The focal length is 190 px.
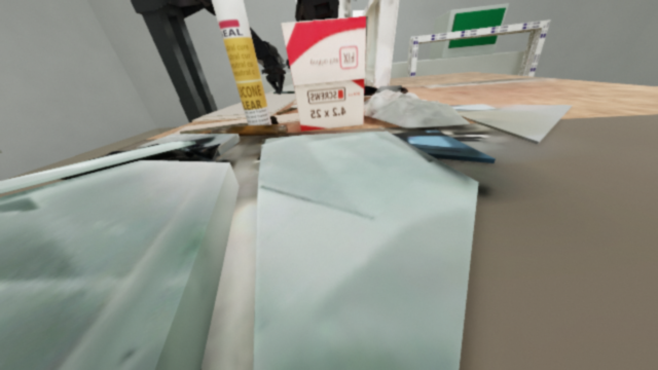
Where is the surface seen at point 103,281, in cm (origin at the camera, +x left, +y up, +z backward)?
(11.0, -4.7, -9.4)

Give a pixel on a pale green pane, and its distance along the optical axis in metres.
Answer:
[48, 177], 0.190 metres

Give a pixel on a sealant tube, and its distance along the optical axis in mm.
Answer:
[244,74], 352 mm

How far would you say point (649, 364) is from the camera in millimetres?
78

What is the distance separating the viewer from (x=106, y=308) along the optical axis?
0.083m

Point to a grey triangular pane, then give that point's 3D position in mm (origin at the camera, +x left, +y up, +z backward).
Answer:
(536, 128), at (-316, 85, -296)

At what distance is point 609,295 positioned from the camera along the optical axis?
0.329 ft

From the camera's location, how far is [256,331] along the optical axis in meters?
0.085

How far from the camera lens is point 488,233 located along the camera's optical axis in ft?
0.459

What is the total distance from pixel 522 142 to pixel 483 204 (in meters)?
0.185

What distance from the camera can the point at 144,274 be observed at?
0.096 m

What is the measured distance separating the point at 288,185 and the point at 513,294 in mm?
172

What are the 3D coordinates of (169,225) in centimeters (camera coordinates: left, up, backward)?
(10.4, -2.6, -12.6)

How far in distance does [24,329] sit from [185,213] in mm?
73

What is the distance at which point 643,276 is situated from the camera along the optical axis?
107 millimetres

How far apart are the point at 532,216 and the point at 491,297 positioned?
92 mm

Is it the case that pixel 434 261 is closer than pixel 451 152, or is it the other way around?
pixel 434 261

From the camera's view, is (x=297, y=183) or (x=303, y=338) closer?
(x=303, y=338)

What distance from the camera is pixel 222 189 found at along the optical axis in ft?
0.546

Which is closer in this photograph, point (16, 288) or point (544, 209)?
point (16, 288)

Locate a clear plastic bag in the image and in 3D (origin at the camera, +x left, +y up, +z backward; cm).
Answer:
(389, 103), at (-12.5, 17.0, -40.3)
